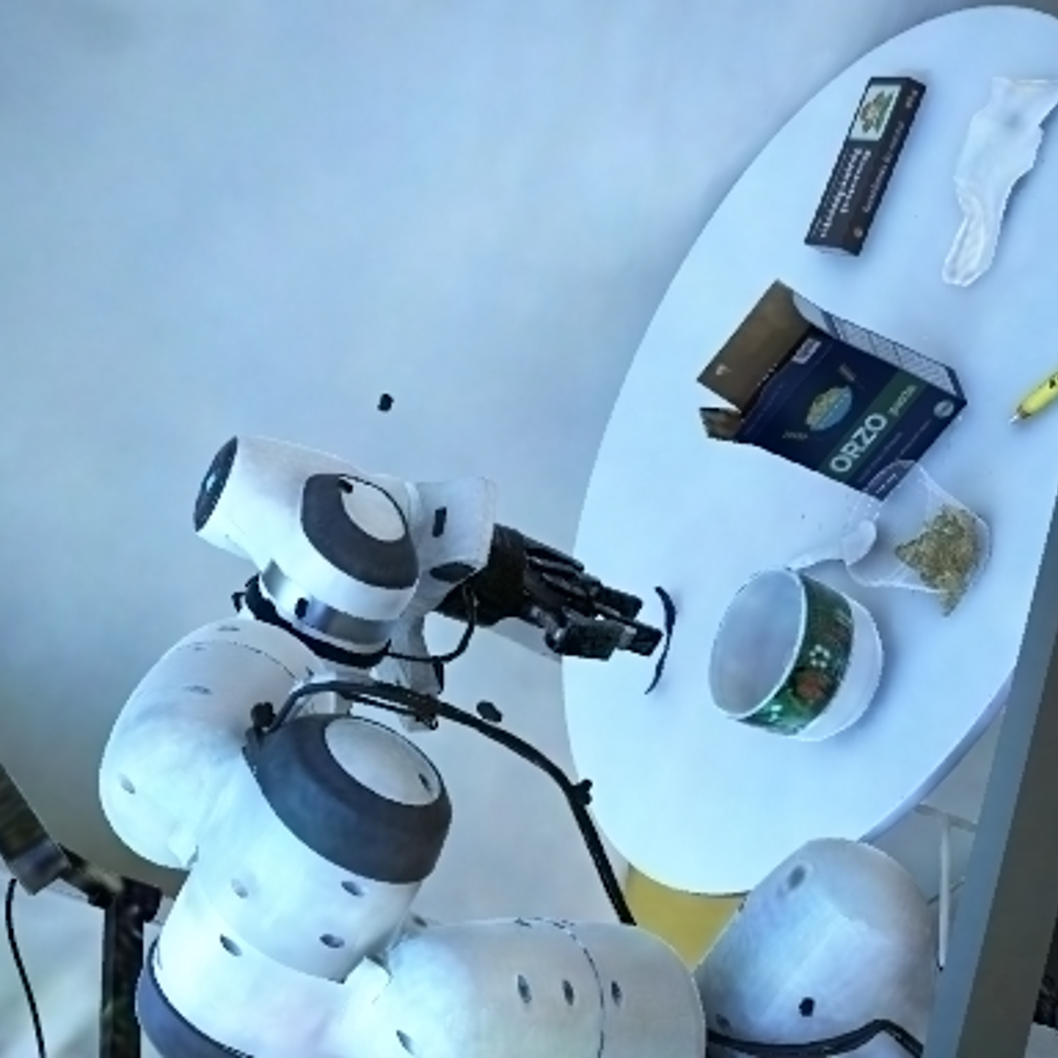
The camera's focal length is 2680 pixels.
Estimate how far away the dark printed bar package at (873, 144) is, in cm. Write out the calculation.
Physical span: about 15.8 cm
Edges: (830, 252), (900, 77)
Span in the image = sqrt((900 - 830)^2 + (252 - 77)^2) = 188 px
Distance = focal length * physical span / span in the image = 2680 * 15.8 / 188 = 225.2 cm
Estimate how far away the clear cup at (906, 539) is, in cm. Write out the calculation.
Physical span: about 10.2 cm
Edges: (860, 497), (961, 589)
Span in the image = sqrt((961 - 860)^2 + (589 - 497)^2) = 137 px
Distance = focal length * physical span / span in the image = 2680 * 10.2 / 137 = 199.5 cm
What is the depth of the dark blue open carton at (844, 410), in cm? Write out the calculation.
Physical span: about 17.5 cm
Edges: (723, 347), (925, 452)
Span in the image = sqrt((925 - 723)^2 + (452 - 347)^2) = 228 px
Distance = focal length * physical span / span in the image = 2680 * 17.5 / 228 = 205.7 cm
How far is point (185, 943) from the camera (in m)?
1.385
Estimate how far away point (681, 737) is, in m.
2.200
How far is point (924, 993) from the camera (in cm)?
154.6
